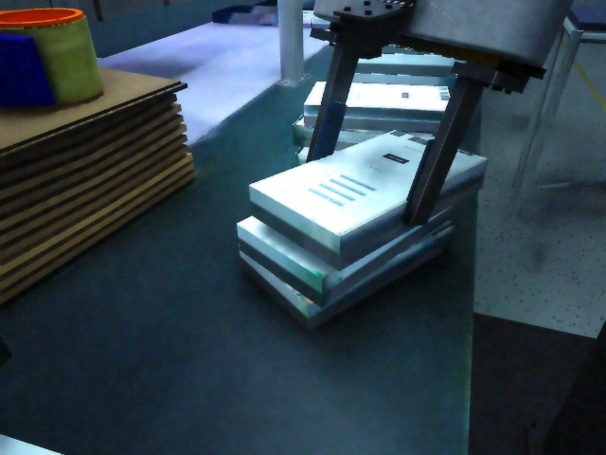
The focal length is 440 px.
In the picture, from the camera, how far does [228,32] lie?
118.7 centimetres

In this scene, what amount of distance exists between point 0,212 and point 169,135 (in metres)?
0.167

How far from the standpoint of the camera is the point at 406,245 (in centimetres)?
33.1

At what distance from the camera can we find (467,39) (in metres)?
0.227

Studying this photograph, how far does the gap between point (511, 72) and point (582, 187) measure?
1786 mm

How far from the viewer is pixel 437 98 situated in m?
0.478

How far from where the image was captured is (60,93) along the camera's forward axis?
1.135 ft

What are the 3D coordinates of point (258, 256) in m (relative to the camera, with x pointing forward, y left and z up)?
(0.316, 0.031, -0.021)

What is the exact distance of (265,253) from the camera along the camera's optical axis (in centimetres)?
30.7

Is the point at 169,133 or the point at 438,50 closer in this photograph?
the point at 438,50

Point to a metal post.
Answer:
(287, 59)

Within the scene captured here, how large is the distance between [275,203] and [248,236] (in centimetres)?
4.6

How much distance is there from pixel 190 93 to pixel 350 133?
15.14 inches

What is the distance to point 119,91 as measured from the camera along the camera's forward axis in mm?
388

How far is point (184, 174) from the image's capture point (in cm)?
47.1

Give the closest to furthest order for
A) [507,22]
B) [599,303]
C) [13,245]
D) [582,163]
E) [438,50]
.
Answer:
1. [507,22]
2. [438,50]
3. [13,245]
4. [599,303]
5. [582,163]

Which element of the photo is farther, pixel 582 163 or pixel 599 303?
pixel 582 163

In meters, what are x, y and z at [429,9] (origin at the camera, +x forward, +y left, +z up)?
(0.240, -0.069, 0.118)
